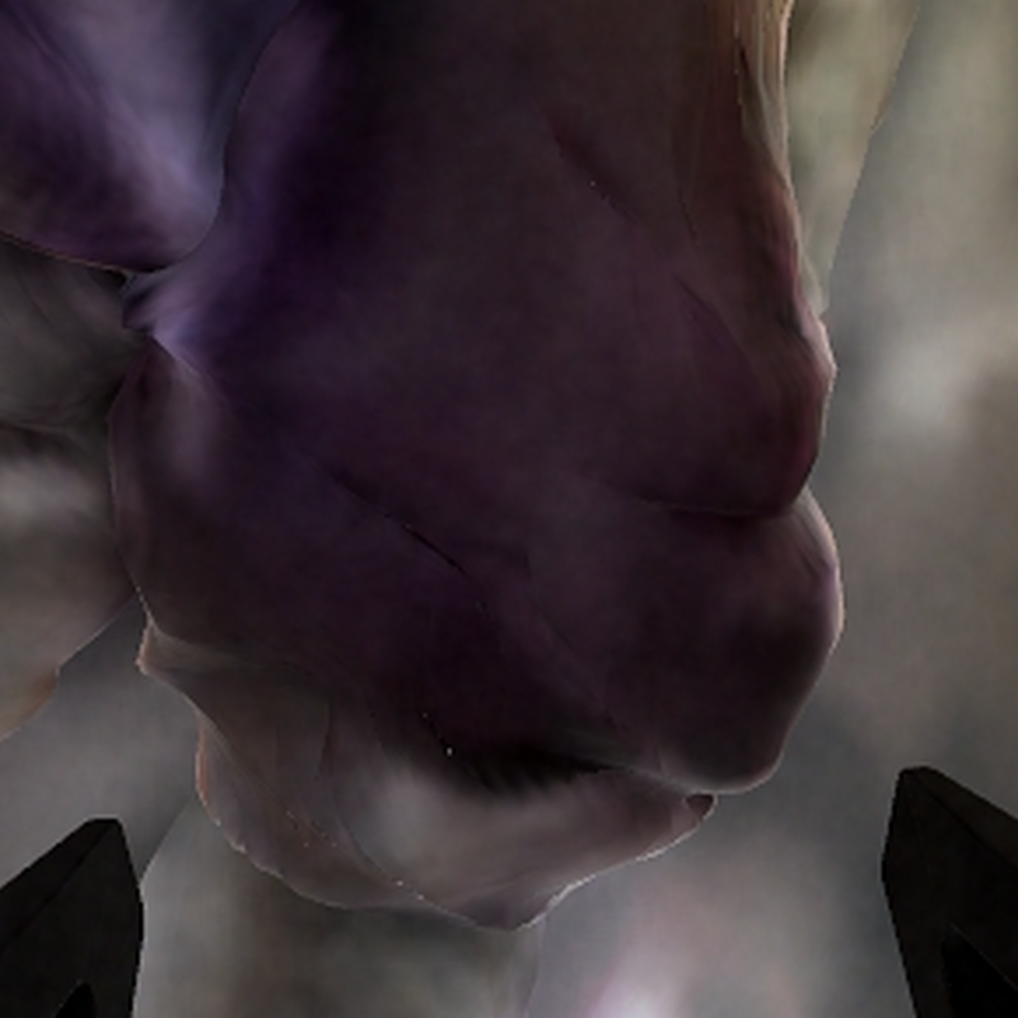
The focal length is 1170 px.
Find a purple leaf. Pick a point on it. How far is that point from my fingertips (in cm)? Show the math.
Where the fingertips would meet: pixel (509, 842), depth ≈ 11.3 cm
Purple leaf: pixel (515, 547), depth ≈ 10.2 cm
Ahead = object depth - fingertip depth = 10.2 - 11.3 = -1.1 cm
Right of the fingertips ≈ 0.1 cm
Down from the fingertips ≈ -2.8 cm
Distance = sqrt(ahead^2 + right^2 + down^2) = sqrt((-1.1)^2 + 0.1^2 + (-2.8)^2) = 3.0 cm
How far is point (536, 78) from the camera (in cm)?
8.6
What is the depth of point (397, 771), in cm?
11.4
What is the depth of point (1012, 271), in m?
0.123
